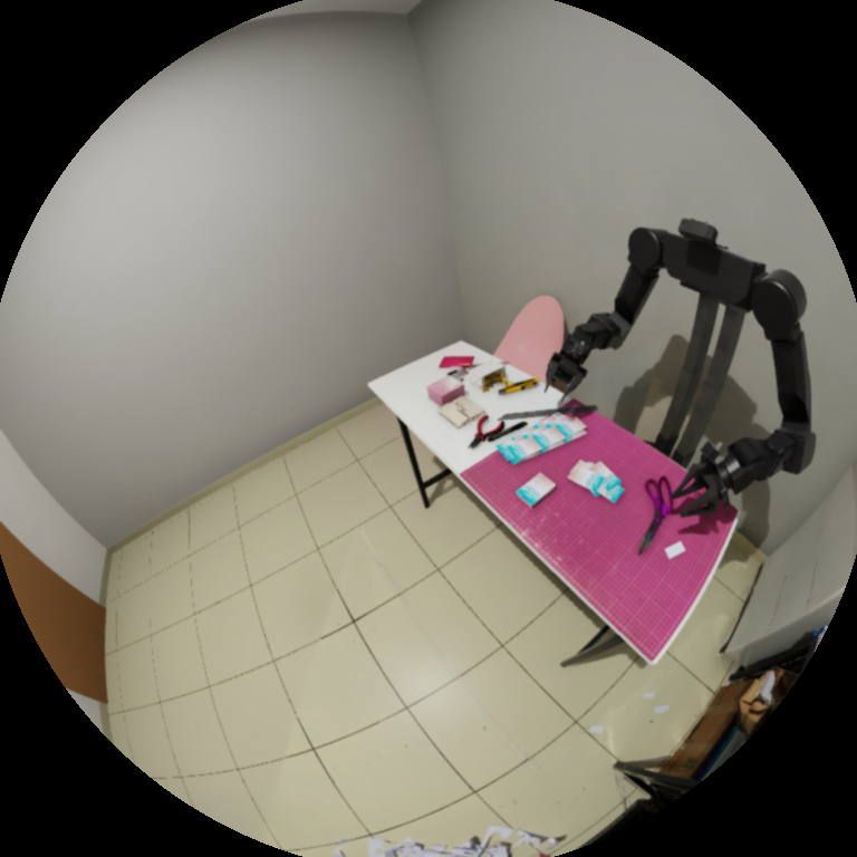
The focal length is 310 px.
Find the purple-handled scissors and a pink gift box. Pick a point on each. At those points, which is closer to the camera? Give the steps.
Purple-handled scissors: at (648, 538), depth ~ 49.6 cm
Pink gift box: at (442, 396), depth ~ 92.3 cm
Compare the depths: 49.6 < 92.3
Closer: purple-handled scissors
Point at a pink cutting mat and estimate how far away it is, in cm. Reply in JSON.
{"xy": [635, 585], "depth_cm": 44.2}
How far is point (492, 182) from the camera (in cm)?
138.4
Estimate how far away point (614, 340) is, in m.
0.85
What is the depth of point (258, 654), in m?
1.04
